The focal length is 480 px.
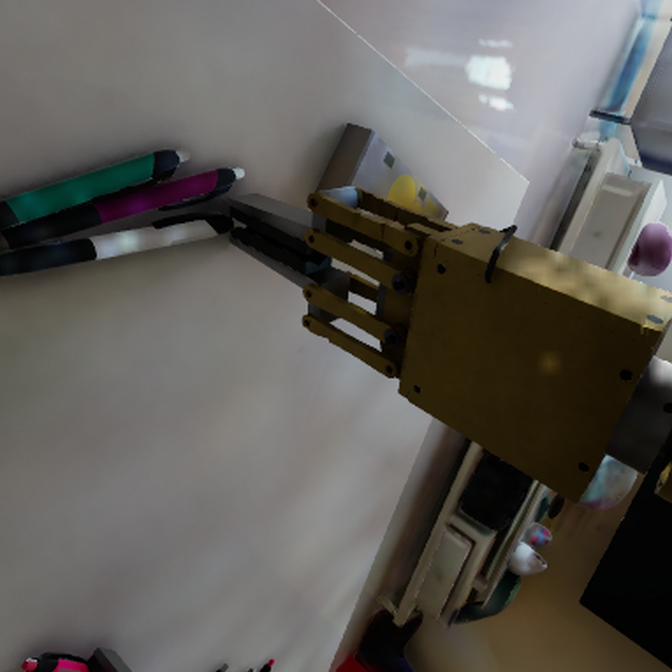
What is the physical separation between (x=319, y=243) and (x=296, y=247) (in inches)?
1.02

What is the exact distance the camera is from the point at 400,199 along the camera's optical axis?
0.38 meters

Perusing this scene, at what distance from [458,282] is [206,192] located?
16.2 cm

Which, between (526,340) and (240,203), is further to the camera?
(240,203)

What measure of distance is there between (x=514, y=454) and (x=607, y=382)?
0.06 m

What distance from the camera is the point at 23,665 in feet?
1.11

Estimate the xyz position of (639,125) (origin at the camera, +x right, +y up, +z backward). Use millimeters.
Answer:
(1155, 805, -1645)

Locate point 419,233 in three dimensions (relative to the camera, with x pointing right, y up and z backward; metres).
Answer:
(0.037, 0.045, -0.201)

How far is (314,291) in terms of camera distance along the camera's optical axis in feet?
0.85

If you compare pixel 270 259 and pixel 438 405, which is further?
pixel 270 259

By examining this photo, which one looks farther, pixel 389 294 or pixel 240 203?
pixel 240 203

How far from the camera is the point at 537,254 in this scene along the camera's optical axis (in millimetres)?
185

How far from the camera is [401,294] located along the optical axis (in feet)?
0.70

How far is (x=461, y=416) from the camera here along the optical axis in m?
0.21

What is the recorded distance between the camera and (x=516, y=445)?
0.19 meters

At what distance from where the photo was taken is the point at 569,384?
165 mm

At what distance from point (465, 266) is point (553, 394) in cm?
5.9
